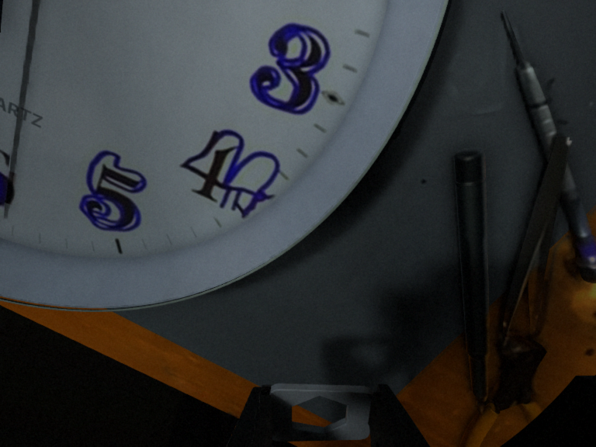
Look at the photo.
The silver precision screwdriver located at 544,114 is at a depth of 13.3 cm.
Measured from the camera, the closer of the slim black cylinder located at 474,203 and the yellow handled cutters located at 524,364 is the slim black cylinder.
The estimated depth of the spot at pixel 482,285 from the camera is 15.7 cm.
The real-world distance between the spot at pixel 479,328 and the slim black cylinder located at 474,203 is approximately 6.3 cm.
The distance between the lens and the spot at pixel 479,328 is 16.7 cm.
